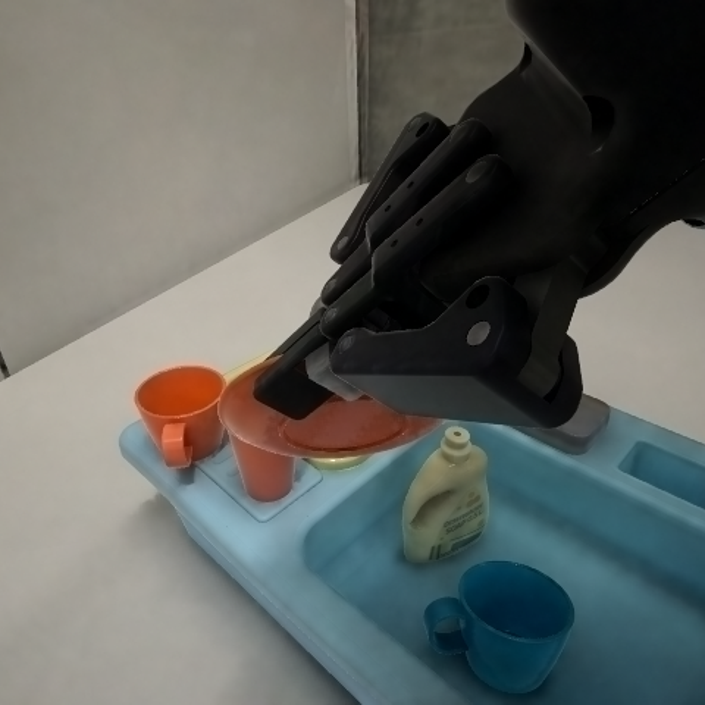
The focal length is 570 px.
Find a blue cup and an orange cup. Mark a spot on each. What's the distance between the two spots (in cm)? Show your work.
Blue cup: at (511, 657), depth ≈ 28.2 cm
Orange cup: at (182, 409), depth ≈ 40.0 cm
Difference across the image ≈ 22.0 cm
Depth difference = 40.0 - 28.2 = 11.8 cm
Total distance = √(difference across the image² + depth difference²) = √(22.0² + 11.8²) = 25.0 cm
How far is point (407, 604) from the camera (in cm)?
34.7
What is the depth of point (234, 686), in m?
0.349
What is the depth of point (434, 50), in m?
1.111
